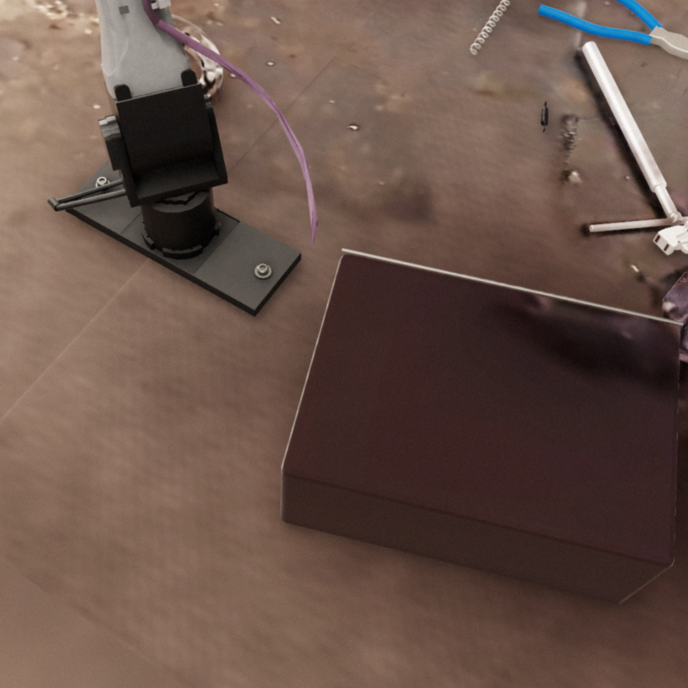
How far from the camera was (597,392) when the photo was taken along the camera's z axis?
60.3 centimetres

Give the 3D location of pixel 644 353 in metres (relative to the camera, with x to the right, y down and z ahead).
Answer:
(0.218, 0.007, 0.623)

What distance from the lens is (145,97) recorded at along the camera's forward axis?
63.3 centimetres

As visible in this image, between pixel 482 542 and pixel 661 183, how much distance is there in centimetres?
43.7

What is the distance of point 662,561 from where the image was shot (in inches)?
21.35

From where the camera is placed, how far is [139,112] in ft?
2.088

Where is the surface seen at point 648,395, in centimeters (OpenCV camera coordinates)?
(21.4, 3.7, 60.5)

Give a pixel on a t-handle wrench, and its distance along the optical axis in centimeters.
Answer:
(588,51), 92.5 centimeters

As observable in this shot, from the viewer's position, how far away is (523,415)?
589 millimetres

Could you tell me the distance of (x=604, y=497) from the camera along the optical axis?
0.561 metres

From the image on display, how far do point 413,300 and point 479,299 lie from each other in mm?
49

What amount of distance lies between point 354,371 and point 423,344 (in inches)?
2.17

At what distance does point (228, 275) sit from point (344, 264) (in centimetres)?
13.3

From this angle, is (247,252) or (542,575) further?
(247,252)

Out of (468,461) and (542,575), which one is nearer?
(468,461)

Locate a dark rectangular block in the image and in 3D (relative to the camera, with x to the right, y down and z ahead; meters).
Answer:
(437, 396), at (0.065, 0.036, 0.592)

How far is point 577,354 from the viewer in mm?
618

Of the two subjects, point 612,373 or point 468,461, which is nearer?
point 468,461

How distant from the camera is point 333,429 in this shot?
1.880 feet
